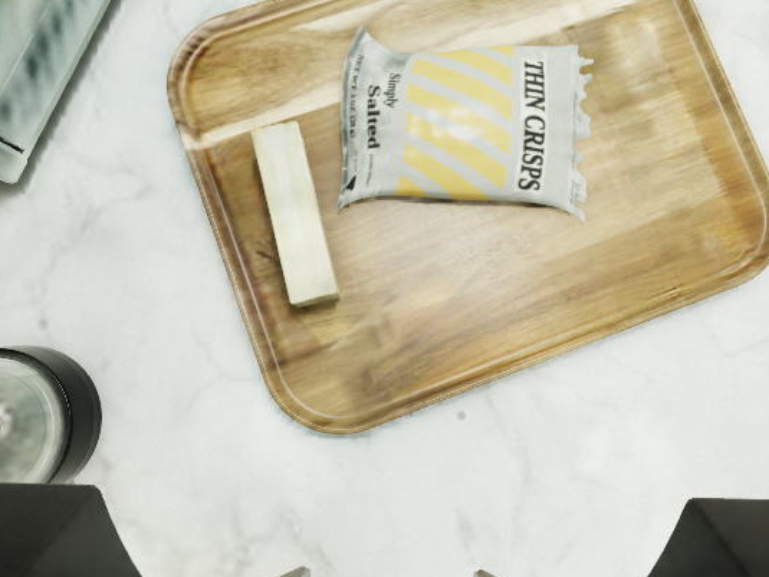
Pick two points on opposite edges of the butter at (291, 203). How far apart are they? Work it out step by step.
Actual size: about 12.0 cm
Edges: (273, 125), (316, 303)
Size in pixels = sqrt((316 - 273)^2 + (303 - 125)^2) = 183 px
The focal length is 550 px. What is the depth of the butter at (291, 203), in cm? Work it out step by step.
Distance = focal length * actual size / size in pixels = 550 * 12.0 / 183 = 36.1 cm
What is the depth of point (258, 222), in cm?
39.2
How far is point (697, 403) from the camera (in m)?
0.407
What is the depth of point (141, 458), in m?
0.380
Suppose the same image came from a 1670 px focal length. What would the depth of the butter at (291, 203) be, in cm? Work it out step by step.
Distance = focal length * actual size / size in pixels = 1670 * 12.0 / 183 = 109.5 cm
